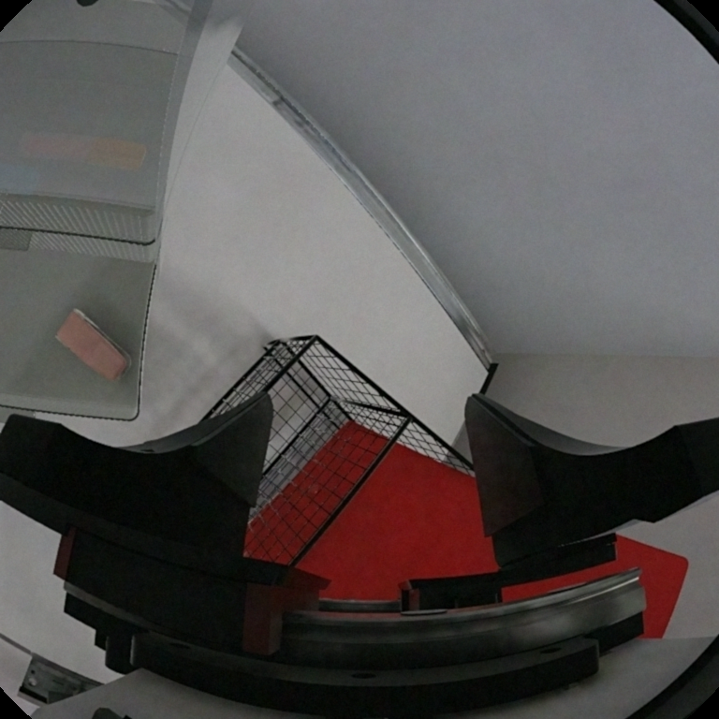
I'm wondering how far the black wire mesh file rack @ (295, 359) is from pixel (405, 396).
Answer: 234 millimetres
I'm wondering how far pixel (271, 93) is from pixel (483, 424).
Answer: 452 millimetres
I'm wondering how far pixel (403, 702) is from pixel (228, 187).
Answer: 365 millimetres
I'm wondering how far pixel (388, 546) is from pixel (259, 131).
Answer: 417 millimetres
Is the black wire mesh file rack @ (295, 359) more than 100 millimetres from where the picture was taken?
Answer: yep
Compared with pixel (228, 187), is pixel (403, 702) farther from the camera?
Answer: nope
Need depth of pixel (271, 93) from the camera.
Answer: 328 millimetres
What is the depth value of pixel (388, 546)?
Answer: 211 millimetres
